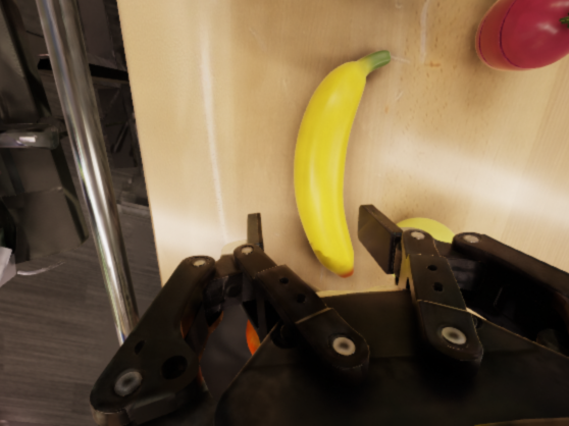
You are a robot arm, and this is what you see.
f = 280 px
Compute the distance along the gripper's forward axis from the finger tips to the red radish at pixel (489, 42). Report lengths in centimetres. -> Close to 5.1 centimetres.
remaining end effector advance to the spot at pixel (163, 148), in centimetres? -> Approximately 7.7 centimetres.
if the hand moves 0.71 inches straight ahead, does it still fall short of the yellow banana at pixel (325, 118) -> yep
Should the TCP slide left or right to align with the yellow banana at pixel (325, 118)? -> Confirmed: right.
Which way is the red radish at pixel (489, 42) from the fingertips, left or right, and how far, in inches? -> Looks like 4.9 inches right.
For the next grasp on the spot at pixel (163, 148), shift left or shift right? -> Left, that's it.
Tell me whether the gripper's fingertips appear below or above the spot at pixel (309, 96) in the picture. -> In the picture, the gripper's fingertips are below the spot at pixel (309, 96).
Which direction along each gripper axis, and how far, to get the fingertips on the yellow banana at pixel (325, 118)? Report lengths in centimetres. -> It's 1.8 centimetres right, 5.5 centimetres up and 4.1 centimetres forward.
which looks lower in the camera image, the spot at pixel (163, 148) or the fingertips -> In the camera image, the fingertips appear lower than the spot at pixel (163, 148).
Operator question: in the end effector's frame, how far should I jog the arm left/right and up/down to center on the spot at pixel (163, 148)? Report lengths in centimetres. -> The alignment correction needed for the spot at pixel (163, 148) in gripper coordinates is 9.9 centimetres left and 3.1 centimetres up.
